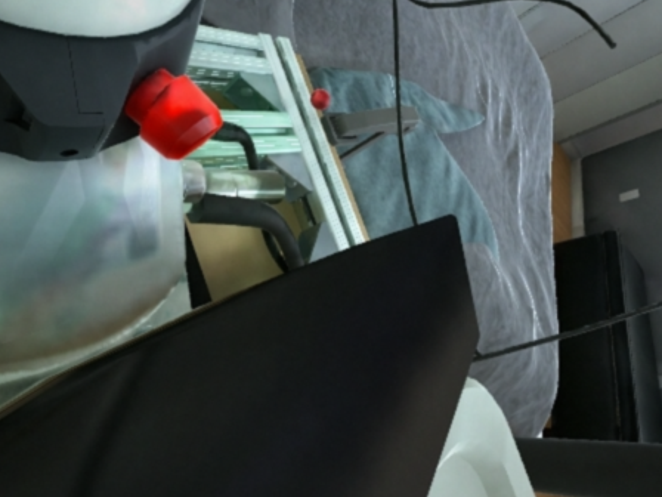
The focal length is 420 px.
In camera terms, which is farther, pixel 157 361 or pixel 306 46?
pixel 306 46

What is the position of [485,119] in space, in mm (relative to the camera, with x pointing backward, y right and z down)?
(-1297, 480, -400)

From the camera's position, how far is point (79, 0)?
0.100m

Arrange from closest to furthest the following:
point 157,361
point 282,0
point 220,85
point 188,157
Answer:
point 157,361 → point 188,157 → point 220,85 → point 282,0

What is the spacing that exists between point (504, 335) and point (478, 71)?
848 mm

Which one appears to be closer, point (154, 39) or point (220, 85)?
point (154, 39)

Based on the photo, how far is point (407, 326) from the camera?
0.549 ft

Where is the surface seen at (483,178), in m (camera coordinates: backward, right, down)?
(-1.260, 0.461, -0.211)

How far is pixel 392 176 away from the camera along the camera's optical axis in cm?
85.4

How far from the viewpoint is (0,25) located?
10.0cm

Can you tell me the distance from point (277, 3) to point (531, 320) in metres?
0.972

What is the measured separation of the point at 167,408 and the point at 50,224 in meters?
0.080

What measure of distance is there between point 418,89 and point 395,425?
99.3cm

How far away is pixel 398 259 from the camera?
175mm

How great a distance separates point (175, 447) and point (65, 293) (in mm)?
84

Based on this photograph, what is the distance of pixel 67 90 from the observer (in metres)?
0.112

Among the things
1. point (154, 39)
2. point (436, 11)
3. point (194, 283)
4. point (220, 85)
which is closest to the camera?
point (154, 39)

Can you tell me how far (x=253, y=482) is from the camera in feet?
0.362

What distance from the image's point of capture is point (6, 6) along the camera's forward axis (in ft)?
0.318

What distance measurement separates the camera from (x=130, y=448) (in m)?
0.095

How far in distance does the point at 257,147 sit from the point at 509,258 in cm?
106.9

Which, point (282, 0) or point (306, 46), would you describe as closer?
point (282, 0)

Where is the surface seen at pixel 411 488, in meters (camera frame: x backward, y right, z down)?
(-0.146, 0.028, 0.083)
